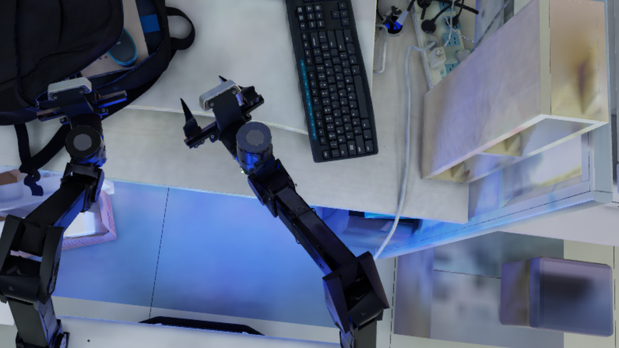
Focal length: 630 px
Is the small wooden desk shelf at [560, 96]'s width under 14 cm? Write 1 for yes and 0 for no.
0
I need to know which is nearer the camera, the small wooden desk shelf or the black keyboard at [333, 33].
the small wooden desk shelf
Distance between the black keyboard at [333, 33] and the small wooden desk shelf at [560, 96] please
roughly 56.2 cm
